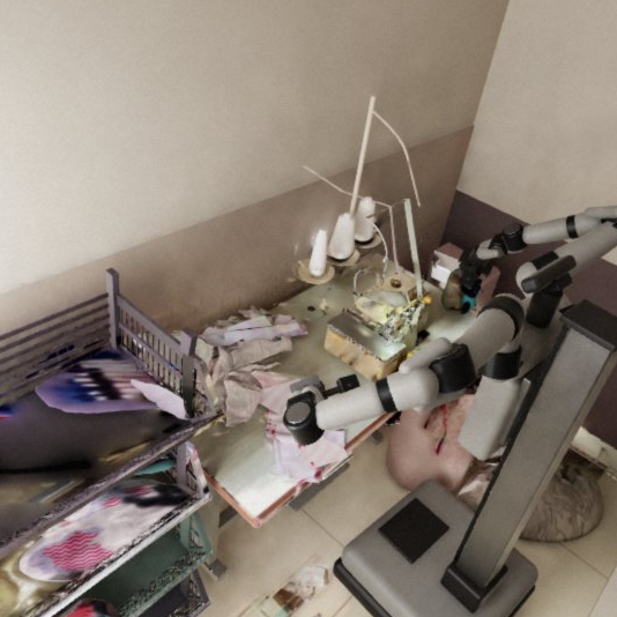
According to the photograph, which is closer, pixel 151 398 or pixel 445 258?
pixel 151 398

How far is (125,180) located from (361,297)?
0.70 meters

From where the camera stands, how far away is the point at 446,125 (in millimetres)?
2290

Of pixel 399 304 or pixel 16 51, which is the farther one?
pixel 399 304

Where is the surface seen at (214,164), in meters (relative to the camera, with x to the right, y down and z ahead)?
(-0.231, -0.355, 1.517)

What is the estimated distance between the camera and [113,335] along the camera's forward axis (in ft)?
4.78

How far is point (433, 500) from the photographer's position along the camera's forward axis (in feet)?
6.99

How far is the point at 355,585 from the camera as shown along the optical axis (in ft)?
6.43

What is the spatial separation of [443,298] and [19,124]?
1.37 metres

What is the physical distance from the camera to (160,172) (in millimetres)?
1406

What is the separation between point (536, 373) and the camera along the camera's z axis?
4.704 ft

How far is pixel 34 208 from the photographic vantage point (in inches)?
48.13

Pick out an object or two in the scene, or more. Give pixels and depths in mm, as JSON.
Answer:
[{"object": "large white thread cone", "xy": [342, 246], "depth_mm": 1948}, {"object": "thread stand", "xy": [328, 274], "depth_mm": 1907}, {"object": "dark slatted plastic rack", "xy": [62, 460], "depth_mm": 1255}]

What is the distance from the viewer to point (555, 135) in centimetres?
224.3

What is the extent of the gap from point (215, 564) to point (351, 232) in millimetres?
1154

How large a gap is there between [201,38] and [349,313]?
0.87 meters

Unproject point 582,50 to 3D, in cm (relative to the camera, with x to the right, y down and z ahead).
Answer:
(94.4, -88.8, 206.6)

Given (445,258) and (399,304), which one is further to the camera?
(445,258)
